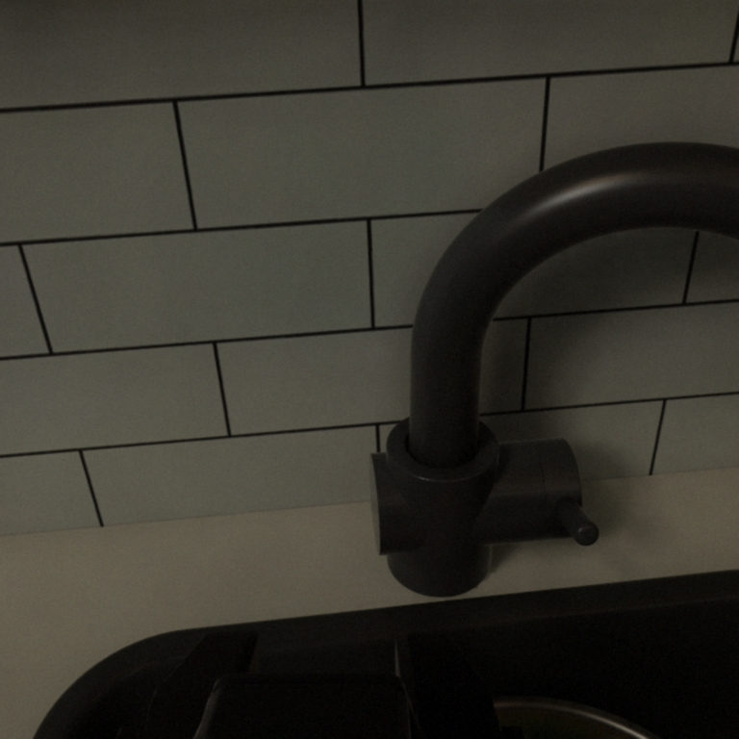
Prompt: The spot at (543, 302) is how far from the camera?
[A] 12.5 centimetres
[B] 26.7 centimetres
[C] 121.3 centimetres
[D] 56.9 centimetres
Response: B

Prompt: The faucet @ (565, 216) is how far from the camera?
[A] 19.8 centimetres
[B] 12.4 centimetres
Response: A

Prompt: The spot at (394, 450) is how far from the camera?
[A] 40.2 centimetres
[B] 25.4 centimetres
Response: B

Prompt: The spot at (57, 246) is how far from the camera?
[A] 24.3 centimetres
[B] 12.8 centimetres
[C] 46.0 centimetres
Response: A

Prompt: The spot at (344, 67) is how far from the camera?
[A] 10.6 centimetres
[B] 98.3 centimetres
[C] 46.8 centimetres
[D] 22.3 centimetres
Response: D

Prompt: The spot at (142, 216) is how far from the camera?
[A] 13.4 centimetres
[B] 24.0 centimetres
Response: B

